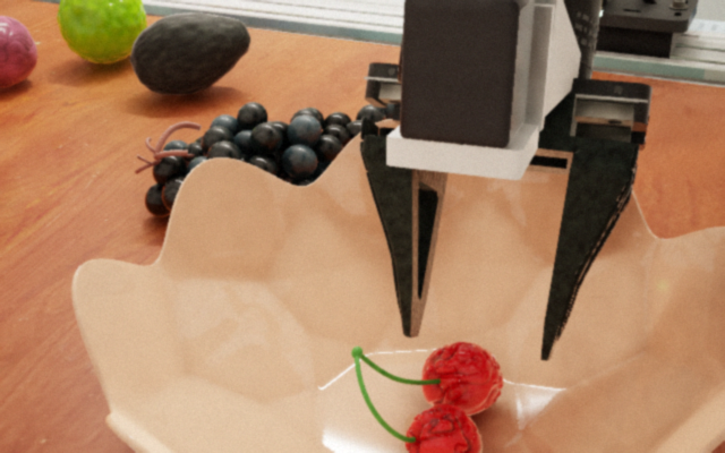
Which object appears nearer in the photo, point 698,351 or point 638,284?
point 698,351

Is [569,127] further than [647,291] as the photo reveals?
No

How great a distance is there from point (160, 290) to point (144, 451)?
0.417 feet

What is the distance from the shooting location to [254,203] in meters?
0.400

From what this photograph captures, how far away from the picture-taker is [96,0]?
0.696 metres

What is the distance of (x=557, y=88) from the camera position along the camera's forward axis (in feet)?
0.921

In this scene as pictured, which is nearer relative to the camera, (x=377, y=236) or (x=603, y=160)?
(x=603, y=160)

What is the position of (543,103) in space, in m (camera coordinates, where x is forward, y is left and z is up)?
(0.262, -0.054, 0.037)

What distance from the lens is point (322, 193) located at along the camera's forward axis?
0.418 m

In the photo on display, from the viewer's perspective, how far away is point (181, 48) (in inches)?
25.04

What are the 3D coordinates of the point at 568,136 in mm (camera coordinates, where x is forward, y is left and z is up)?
(298, -70, 31)

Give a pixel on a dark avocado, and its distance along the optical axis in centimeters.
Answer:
(172, 63), 63.8 centimeters

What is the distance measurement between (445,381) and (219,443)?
0.289ft

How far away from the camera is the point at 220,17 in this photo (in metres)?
0.653

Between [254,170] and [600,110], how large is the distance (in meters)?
0.167

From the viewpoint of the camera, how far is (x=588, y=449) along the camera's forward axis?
31.2 cm

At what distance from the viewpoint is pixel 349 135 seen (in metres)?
0.533

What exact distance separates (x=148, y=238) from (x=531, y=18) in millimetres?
303
